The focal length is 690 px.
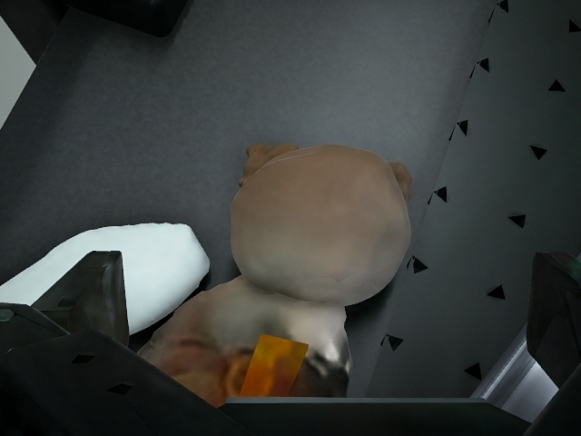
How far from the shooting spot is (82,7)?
0.816 feet

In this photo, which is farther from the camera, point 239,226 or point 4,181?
point 4,181

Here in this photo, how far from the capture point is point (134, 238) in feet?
0.69

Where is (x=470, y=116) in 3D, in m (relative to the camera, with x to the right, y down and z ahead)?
(0.061, -0.034, 0.231)

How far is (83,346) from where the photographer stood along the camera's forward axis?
0.08 meters

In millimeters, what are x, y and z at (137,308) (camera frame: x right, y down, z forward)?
(-46, 27, 204)

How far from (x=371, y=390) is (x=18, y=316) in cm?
13.0

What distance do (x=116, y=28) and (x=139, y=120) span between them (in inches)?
1.53

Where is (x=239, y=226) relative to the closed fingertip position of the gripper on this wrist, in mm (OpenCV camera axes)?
(-22, -11, 41)

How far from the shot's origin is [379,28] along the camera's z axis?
253mm

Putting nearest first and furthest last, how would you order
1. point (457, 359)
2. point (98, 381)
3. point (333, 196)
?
1. point (98, 381)
2. point (333, 196)
3. point (457, 359)

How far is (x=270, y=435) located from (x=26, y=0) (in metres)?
0.23

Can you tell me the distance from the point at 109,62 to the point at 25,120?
0.118ft

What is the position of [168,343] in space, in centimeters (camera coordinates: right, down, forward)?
(-3.5, 3.6, 19.5)

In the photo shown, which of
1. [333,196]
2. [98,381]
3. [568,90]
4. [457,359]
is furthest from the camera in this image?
[568,90]

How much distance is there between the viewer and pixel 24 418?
7.2cm

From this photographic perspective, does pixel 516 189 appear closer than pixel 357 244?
No

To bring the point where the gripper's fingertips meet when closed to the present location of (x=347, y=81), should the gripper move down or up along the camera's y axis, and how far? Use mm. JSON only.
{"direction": "up", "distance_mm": 63}

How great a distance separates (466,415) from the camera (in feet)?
0.25

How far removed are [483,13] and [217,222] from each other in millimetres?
126

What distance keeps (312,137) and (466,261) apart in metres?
0.07

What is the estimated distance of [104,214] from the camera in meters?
0.23

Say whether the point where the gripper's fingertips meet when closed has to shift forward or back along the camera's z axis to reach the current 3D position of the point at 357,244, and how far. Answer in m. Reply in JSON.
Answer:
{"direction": "forward", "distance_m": 0.029}

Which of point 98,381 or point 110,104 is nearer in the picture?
point 98,381

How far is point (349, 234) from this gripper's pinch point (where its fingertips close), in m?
0.03

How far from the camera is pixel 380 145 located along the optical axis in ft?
0.79

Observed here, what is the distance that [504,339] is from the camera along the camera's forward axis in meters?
0.21
